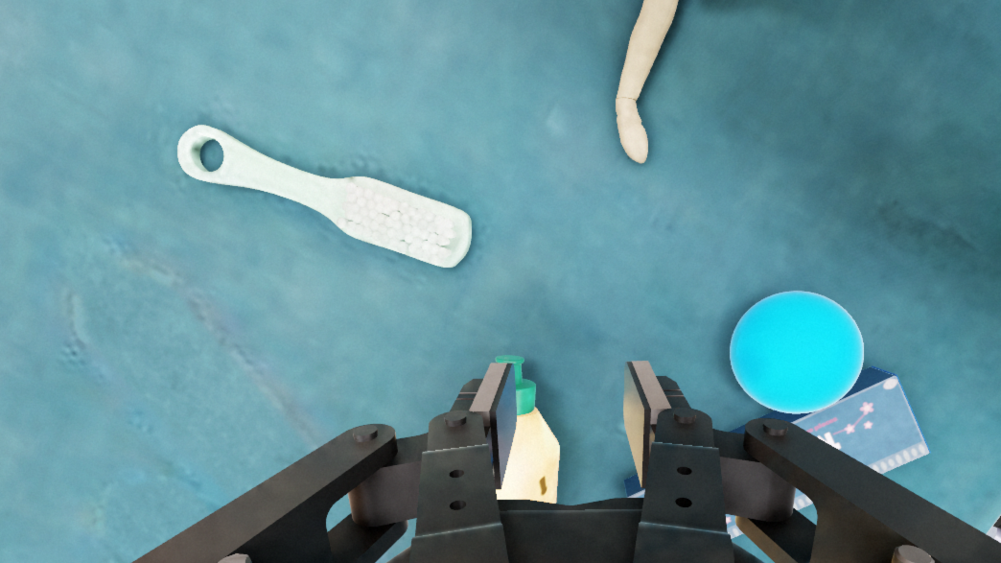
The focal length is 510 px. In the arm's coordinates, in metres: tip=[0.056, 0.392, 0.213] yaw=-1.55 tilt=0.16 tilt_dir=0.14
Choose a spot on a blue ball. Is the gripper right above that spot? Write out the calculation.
Blue ball: at (808, 373)
Where the gripper would land: (574, 333)
Offset right in the image ~ 0.108 m
Offset up in the image ~ -0.011 m
Image right, in the arm's axes = (cos(yaw), sin(yaw)) = (cos(-1.55), sin(-1.55)) = (0.021, -1.000)
Image up, in the arm's axes = (-sin(yaw), cos(yaw)) = (1.000, 0.021)
Move = offset right * image right + offset up * image up = 0.108 * (0.021, -1.000) + (-0.011) * (1.000, 0.021) = (-0.009, -0.108) m
Target = tip + move = (0.056, 0.392) + (-0.009, -0.108) = (0.047, 0.284) m
Length of the move = sqrt((-0.009)**2 + (-0.108)**2) = 0.108 m
Lined up (within 0.02 m)? 0.108 >= 0.02, so no
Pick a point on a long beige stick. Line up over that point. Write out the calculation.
Long beige stick: at (644, 28)
Where the gripper would land: (574, 333)
Offset right in the image ~ 0.037 m
Offset up in the image ~ 0.155 m
Image right, in the arm's axes = (cos(yaw), sin(yaw)) = (cos(-1.55), sin(-1.55)) = (0.021, -1.000)
Image up, in the arm's axes = (-sin(yaw), cos(yaw)) = (1.000, 0.021)
Move = offset right * image right + offset up * image up = 0.037 * (0.021, -1.000) + 0.155 * (1.000, 0.021) = (0.156, -0.034) m
Target = tip + move = (0.056, 0.392) + (0.156, -0.034) = (0.212, 0.358) m
Length of the move = sqrt(0.156**2 + (-0.034)**2) = 0.160 m
Already lined up (within 0.02 m)? 0.160 >= 0.02, so no
